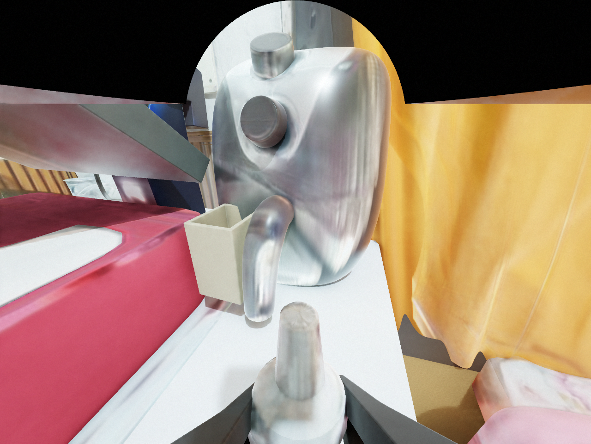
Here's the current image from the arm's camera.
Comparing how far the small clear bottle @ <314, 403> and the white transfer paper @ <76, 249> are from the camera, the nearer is the small clear bottle.
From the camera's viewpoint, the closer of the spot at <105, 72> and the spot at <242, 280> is the spot at <105, 72>.
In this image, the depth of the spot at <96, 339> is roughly 6.7 inches.
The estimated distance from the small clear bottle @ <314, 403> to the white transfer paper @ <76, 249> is 10.6 inches.
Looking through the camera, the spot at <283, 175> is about 8.6 inches away.
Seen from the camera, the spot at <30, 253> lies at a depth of 7.9 inches.
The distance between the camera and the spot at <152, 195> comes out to 14.9 inches.
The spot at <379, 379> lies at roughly 7.8 inches from the camera.
